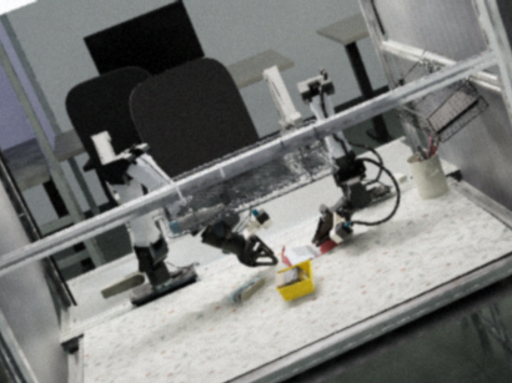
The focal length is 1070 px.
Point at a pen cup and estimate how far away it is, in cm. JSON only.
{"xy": [428, 179], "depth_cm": 299.1}
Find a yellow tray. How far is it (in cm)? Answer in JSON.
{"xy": [307, 265], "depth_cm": 278.9}
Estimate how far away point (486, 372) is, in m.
3.587
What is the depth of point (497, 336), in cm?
345.7
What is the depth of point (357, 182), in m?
2.840
